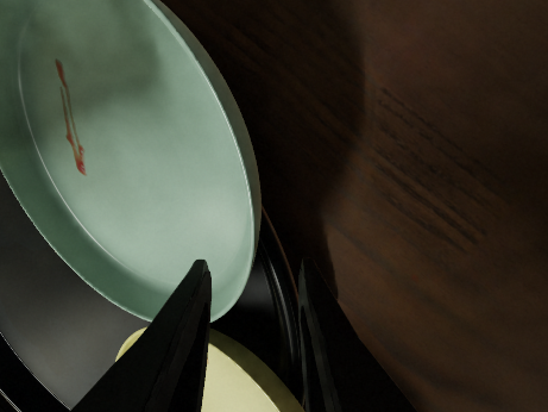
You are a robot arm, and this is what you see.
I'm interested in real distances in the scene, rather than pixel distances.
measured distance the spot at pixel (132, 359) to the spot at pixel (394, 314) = 136 mm.
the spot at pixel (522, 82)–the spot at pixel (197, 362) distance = 145 mm.
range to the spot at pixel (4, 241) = 259 mm.
